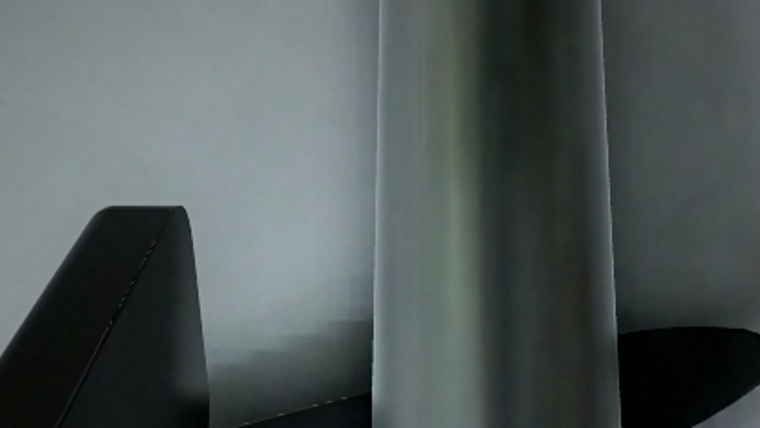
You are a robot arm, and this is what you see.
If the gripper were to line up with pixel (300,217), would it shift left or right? left
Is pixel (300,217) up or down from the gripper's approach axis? down
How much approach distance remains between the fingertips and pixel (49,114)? 5.3 centimeters
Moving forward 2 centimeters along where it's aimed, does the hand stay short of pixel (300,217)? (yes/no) yes
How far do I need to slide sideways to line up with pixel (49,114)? left 5.7 centimeters
